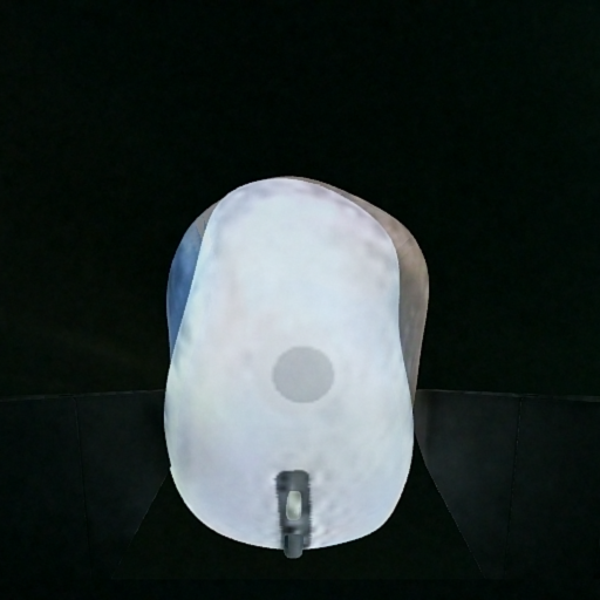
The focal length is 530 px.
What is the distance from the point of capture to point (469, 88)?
152mm

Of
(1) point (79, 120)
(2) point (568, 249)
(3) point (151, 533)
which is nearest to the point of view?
(1) point (79, 120)

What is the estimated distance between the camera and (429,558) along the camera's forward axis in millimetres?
259

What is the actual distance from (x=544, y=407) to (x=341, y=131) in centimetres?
10.8

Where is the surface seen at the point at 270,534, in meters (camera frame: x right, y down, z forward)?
(-0.007, 0.054, 0.122)

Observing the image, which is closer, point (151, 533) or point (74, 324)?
point (74, 324)

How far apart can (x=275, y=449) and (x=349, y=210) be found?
0.048 m

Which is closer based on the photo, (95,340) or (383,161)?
(383,161)

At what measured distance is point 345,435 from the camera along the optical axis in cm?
10.0

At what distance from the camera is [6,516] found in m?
0.066

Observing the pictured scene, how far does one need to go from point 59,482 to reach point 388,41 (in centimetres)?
13.3

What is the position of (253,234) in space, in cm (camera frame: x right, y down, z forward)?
(-0.9, -1.2, 9.8)

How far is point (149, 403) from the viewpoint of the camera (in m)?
0.108

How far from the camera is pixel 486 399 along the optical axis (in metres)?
0.092

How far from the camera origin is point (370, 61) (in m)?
0.149

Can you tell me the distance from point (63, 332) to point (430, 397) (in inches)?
5.39

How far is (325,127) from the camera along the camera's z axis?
157 mm

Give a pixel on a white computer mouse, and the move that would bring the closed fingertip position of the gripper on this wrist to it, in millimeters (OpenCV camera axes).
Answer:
(279, 421), offset (-5, -4, -38)
